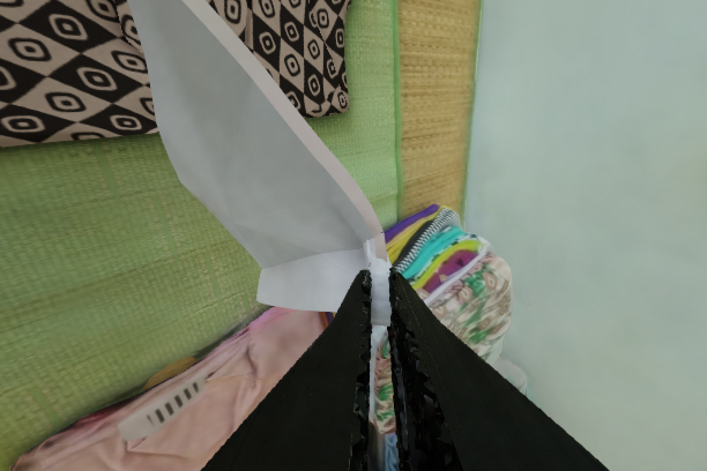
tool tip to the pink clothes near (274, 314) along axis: 8.3 inches
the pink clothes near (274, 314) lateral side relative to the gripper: left
